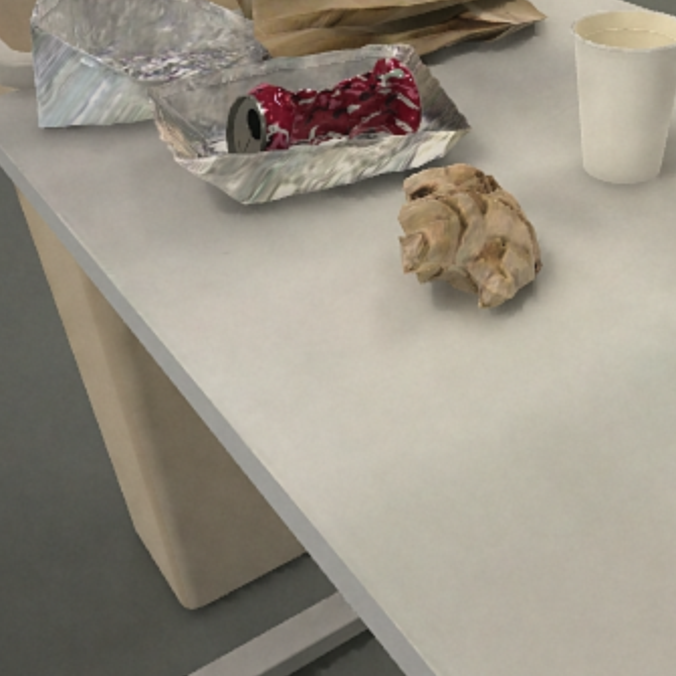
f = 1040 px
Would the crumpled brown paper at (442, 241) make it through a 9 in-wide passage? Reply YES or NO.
YES
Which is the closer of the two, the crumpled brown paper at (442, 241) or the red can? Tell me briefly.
Pretty sure it's the crumpled brown paper.
